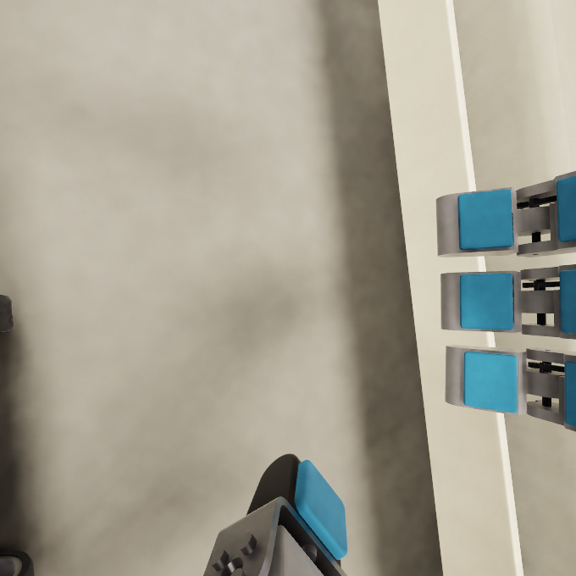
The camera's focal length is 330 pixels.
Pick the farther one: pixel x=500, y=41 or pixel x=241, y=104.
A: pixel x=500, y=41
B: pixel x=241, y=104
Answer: B: pixel x=241, y=104
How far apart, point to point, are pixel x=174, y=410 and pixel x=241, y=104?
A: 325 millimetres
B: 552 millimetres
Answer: B: 552 millimetres
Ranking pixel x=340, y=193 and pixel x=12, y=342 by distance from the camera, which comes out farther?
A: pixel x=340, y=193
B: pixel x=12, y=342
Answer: A: pixel x=340, y=193
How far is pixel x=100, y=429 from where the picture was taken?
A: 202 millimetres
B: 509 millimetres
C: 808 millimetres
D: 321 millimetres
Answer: B: 509 millimetres
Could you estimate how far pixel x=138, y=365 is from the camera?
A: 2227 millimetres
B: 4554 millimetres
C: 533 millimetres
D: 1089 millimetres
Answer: C: 533 millimetres
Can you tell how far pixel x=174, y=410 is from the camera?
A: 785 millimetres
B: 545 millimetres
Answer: B: 545 millimetres
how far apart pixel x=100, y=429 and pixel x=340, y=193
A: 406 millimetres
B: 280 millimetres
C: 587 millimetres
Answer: C: 587 millimetres
